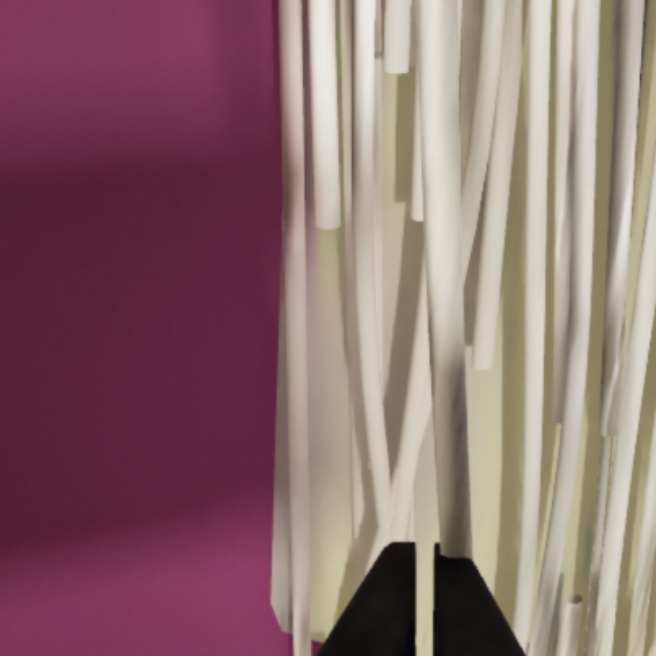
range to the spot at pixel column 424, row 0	77 mm.
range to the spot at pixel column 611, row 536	171 mm.
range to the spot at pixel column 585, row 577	187 mm.
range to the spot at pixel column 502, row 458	175 mm.
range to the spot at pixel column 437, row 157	83 mm.
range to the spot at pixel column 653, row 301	150 mm.
